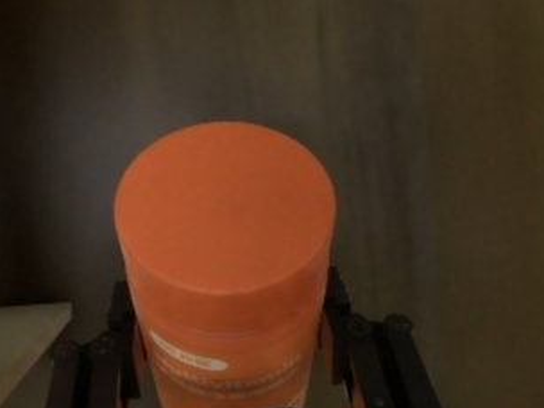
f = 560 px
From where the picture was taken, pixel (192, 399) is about 16.1cm away.
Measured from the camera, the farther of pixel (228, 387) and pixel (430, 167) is pixel (430, 167).
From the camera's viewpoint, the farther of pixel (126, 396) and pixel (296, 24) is pixel (296, 24).
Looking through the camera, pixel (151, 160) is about 13.8cm away.
